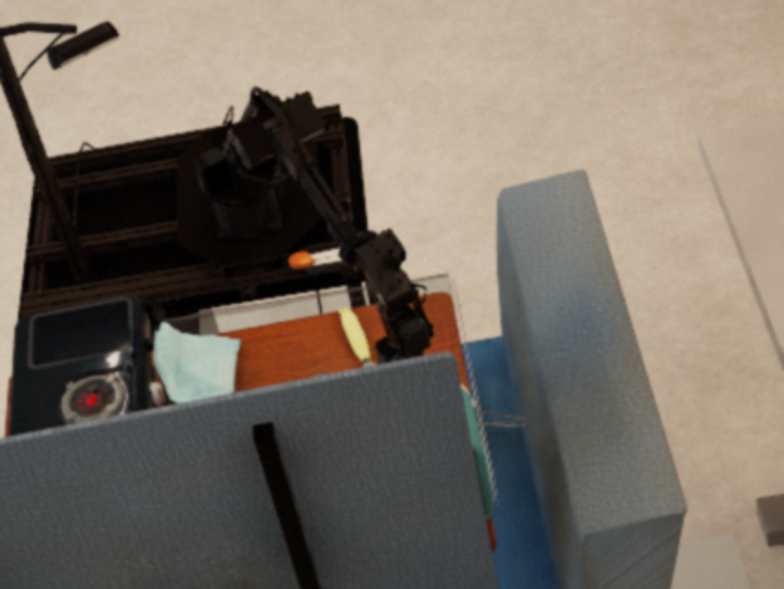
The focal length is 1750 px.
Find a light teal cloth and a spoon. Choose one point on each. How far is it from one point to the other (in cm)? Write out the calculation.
Light teal cloth: at (190, 361), depth ≈ 222.8 cm
Spoon: at (351, 322), depth ≈ 219.8 cm
Difference in the image plane ≈ 20.8 cm
Depth difference = 222.8 - 219.8 = 3.0 cm
Total distance = sqrt(difference in the image plane^2 + depth difference^2) = sqrt(20.8^2 + 3.0^2) = 21.0 cm
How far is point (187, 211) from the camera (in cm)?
241.8
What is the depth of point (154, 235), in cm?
244.7
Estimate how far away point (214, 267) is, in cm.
237.3
